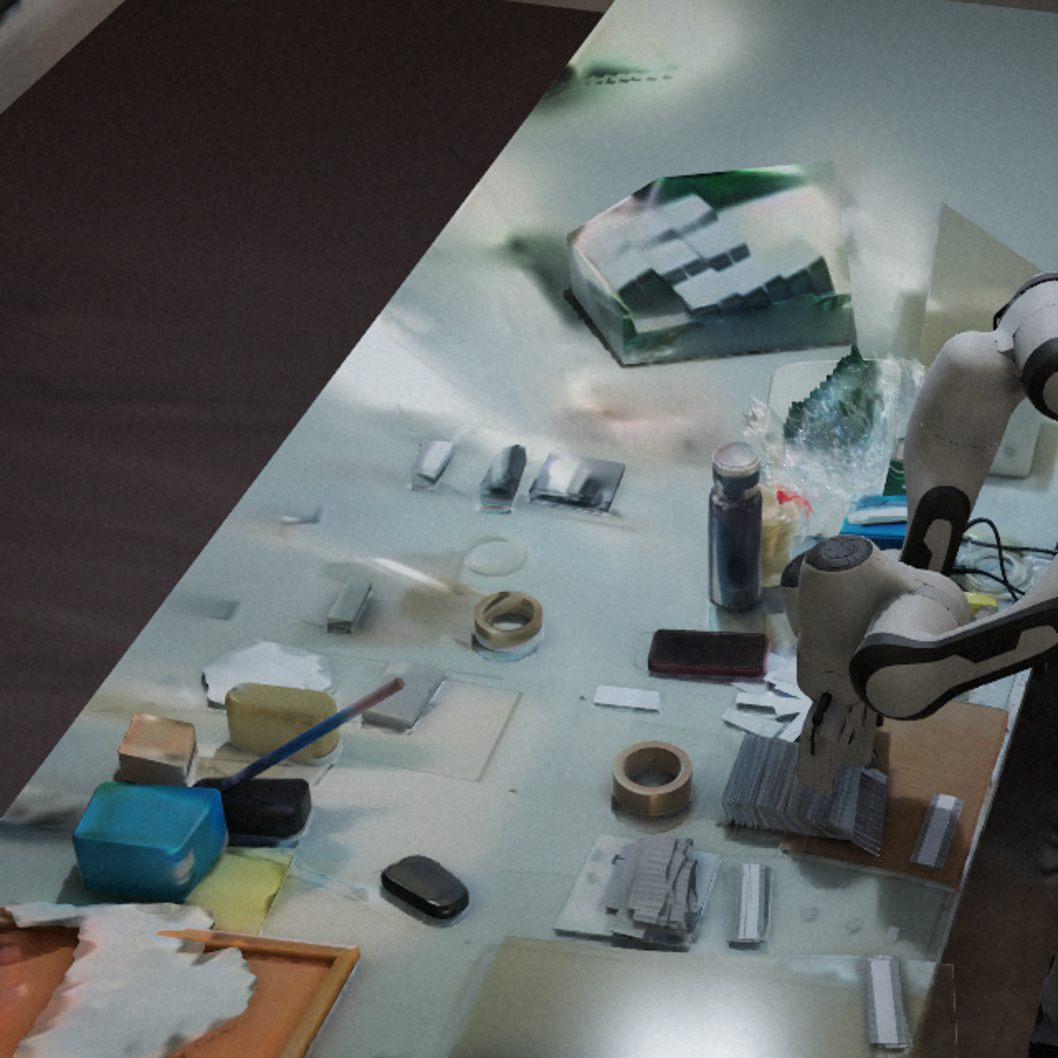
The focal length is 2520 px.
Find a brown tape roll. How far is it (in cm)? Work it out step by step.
Position in the image: (680, 766)
Opposite edges: (613, 777), (692, 777)
Size in the image = 692 - 613 = 79 px
Physical size ≈ 9.9 cm
Depth = focal length * physical size / size in the image = 2520 * 9.9 / 79 = 315.8 cm
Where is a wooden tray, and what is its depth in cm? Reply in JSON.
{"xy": [308, 967], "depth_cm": 298.7}
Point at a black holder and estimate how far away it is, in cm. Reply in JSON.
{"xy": [247, 814], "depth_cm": 316.0}
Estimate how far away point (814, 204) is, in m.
4.195
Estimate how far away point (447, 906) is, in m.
3.045
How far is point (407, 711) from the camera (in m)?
3.334
